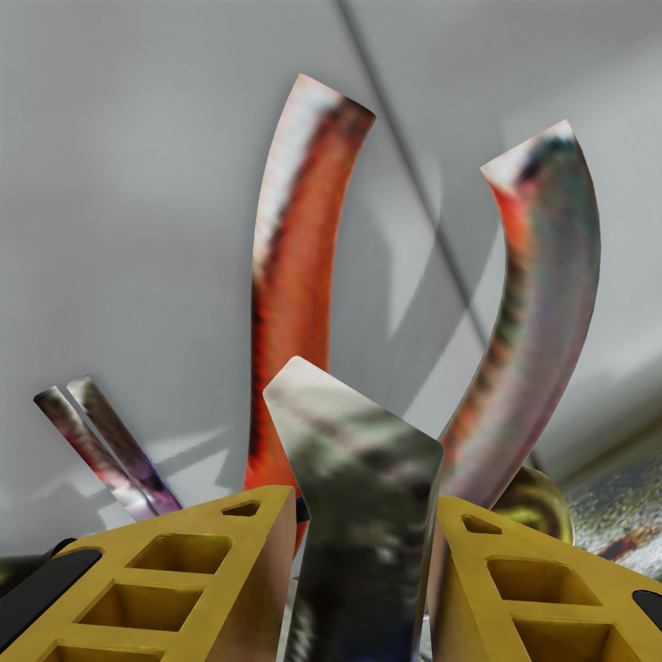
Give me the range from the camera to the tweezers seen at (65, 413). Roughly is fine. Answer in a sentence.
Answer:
The tweezers seen at (65, 413) lies at roughly 14 centimetres from the camera.
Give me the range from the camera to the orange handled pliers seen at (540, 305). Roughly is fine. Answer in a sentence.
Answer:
The orange handled pliers seen at (540, 305) lies at roughly 11 centimetres from the camera.
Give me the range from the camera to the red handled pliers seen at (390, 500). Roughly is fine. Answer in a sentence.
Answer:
The red handled pliers seen at (390, 500) lies at roughly 7 centimetres from the camera.
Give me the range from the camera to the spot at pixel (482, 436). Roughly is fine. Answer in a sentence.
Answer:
The spot at pixel (482, 436) lies at roughly 12 centimetres from the camera.
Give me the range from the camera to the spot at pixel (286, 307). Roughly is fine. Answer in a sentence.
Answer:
The spot at pixel (286, 307) lies at roughly 12 centimetres from the camera.
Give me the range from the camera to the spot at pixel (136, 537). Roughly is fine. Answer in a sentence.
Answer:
The spot at pixel (136, 537) lies at roughly 7 centimetres from the camera.
